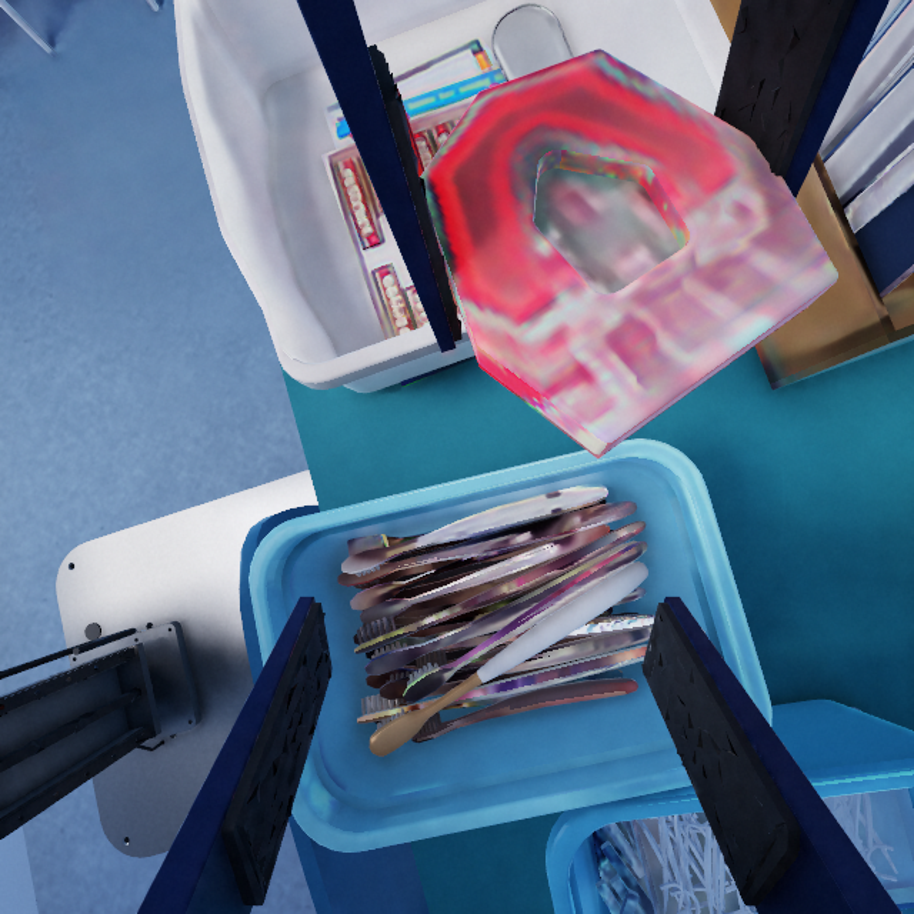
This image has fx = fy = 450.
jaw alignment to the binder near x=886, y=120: 7 in right; 6 in up
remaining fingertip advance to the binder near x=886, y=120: 6 in
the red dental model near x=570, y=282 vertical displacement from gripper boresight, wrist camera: 4 in up
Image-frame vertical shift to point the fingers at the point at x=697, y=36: up
